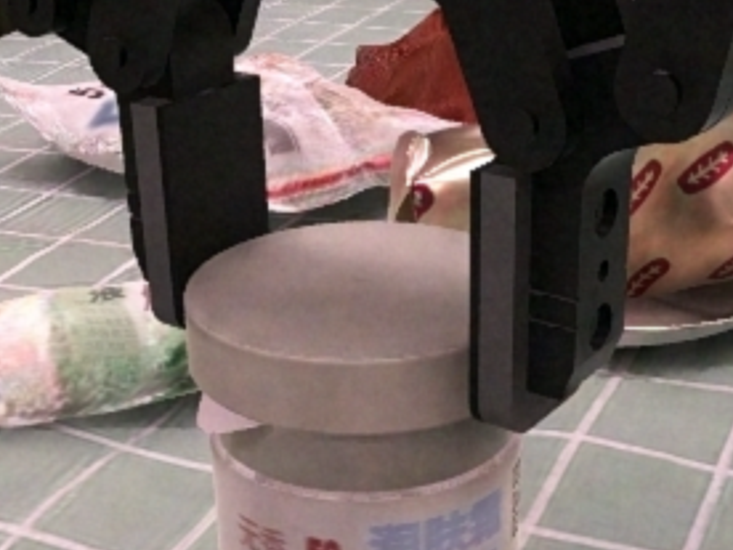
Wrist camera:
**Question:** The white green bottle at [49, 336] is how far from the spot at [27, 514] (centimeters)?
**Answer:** 5.7 cm.

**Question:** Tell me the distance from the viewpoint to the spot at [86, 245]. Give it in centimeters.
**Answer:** 54.9 cm.

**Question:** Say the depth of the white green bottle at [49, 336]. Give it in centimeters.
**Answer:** 39.6 cm.

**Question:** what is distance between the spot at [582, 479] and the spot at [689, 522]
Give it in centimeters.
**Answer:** 3.0 cm.

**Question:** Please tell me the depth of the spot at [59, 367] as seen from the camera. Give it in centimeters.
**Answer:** 39.5 cm.

